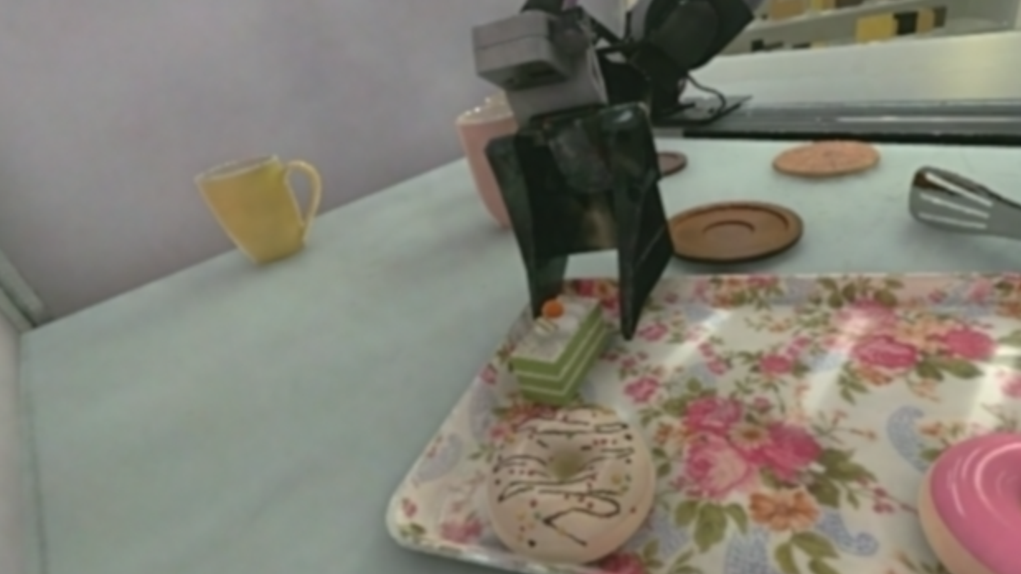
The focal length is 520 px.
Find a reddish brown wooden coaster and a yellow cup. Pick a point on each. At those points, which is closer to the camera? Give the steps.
Reddish brown wooden coaster: pixel (734, 231), depth ≈ 43.0 cm
Yellow cup: pixel (251, 200), depth ≈ 54.2 cm
Compare the depths: 43.0 < 54.2
Answer: reddish brown wooden coaster
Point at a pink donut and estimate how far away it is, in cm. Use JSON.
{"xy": [1011, 503], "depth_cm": 16.4}
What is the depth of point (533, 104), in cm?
30.9
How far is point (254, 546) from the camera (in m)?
0.242
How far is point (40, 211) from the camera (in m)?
0.556
